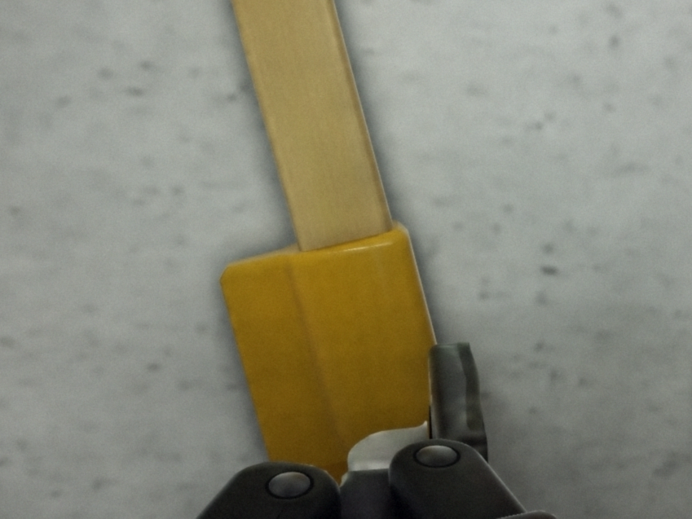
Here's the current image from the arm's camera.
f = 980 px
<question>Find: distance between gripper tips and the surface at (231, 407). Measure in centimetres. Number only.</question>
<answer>7.2</answer>
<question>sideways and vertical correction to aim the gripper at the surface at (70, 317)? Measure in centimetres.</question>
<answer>9.6 left, 0.4 up</answer>
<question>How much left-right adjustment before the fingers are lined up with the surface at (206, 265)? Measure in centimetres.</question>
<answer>6.9 left</answer>
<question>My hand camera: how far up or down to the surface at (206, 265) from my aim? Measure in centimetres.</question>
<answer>1.4 up</answer>
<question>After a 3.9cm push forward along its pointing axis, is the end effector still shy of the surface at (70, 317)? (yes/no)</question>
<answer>no</answer>
